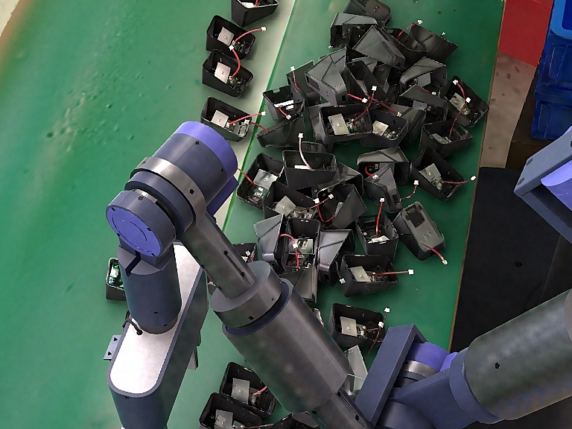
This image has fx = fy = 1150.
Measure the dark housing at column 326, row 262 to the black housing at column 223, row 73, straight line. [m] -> About 0.36 meters
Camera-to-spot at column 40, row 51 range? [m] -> About 1.62 meters
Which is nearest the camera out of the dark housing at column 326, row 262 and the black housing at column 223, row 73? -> The dark housing
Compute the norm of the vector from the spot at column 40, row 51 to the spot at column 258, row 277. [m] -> About 0.79 meters
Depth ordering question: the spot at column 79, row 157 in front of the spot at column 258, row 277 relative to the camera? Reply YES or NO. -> NO
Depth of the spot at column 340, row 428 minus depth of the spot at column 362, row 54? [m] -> About -0.54 meters
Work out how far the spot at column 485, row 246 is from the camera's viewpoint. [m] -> About 1.82 meters
